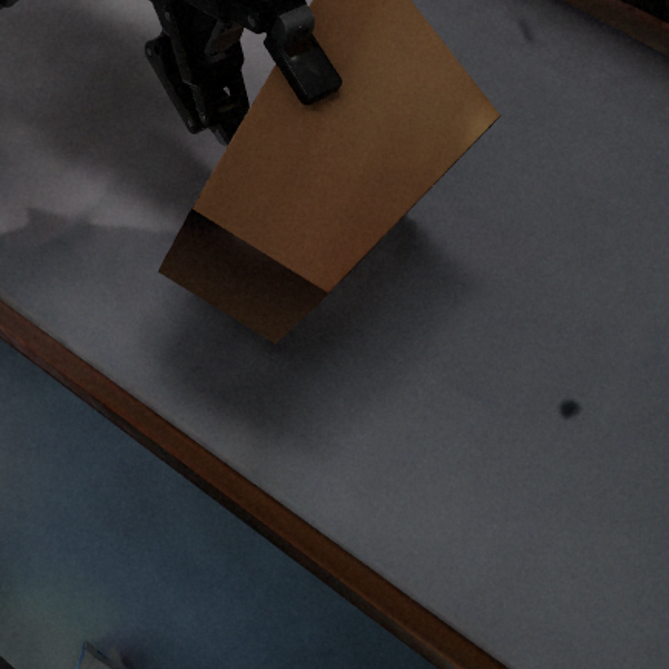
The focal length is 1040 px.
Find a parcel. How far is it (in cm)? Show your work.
Location: (363, 176)
Edge pixels: (245, 324), (427, 21)
Size in the image = sqrt((427 - 245)**2 + (324 - 21)**2) = 353 px
True size ~ 17.1 cm
Depth = focal length * true size / size in the image = 1040 * 17.1 / 353 = 50.4 cm
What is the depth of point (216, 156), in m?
0.64
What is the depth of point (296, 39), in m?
0.48
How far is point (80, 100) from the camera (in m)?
0.68
